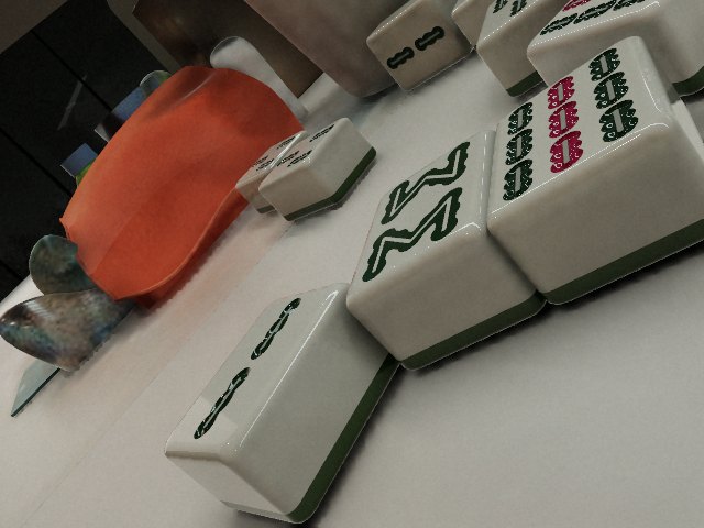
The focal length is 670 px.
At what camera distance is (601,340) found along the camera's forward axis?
107mm

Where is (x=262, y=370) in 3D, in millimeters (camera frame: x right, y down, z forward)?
(-18, 21, 132)

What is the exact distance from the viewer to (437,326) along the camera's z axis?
12.7cm

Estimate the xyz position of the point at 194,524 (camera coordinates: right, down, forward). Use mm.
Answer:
(-37, 61, 157)

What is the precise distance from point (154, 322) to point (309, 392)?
24.7 centimetres

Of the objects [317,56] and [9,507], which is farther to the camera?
[317,56]

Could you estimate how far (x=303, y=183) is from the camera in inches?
10.75

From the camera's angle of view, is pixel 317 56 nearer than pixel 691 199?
No

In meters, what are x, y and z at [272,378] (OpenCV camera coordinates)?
(-0.015, 0.022, 0.125)

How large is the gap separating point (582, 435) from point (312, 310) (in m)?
0.060

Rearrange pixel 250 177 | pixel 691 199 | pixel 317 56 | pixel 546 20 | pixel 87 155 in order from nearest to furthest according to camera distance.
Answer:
1. pixel 691 199
2. pixel 546 20
3. pixel 250 177
4. pixel 317 56
5. pixel 87 155

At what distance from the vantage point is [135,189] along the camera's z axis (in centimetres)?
44.2

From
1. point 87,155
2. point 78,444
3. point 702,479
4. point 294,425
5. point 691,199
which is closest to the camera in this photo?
point 702,479

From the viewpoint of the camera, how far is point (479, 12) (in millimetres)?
280

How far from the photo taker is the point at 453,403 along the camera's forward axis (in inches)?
4.81

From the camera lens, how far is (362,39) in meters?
0.351

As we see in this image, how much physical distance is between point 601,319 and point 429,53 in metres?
0.228

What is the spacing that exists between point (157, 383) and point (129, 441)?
0.109 feet

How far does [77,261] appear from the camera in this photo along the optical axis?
45.6 cm

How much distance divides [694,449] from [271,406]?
2.73 inches

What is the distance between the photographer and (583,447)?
94 millimetres

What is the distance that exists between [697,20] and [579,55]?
0.088 ft

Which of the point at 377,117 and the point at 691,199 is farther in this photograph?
the point at 377,117
